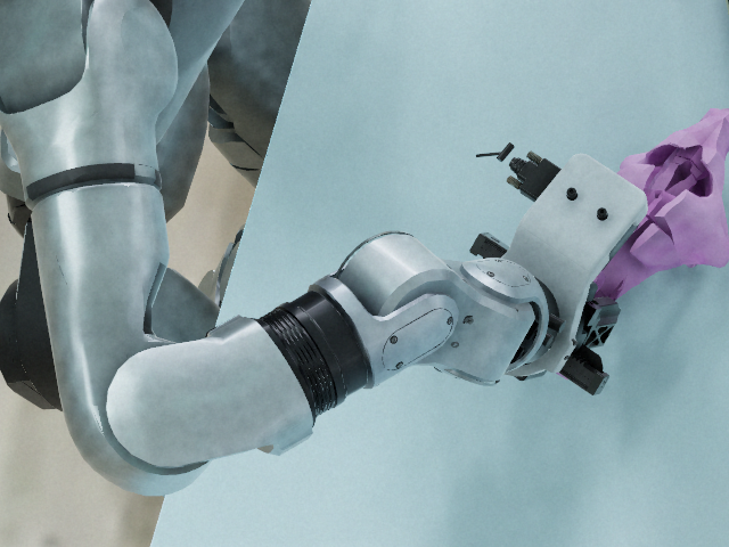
Q: Assess if point 68,203 is at a larger distance from the camera than point 180,301. (Y/N)
A: N
Q: How far do you reckon point 608,313 is from point 163,357 in m?
A: 0.32
Q: Distance from camera to point 92,177: does it exceed 2 metres? (Y/N)
A: N
Q: the depth at point 78,418 in m?
A: 1.63
Q: What distance is point 416,301 from the camera at in m?
A: 1.66
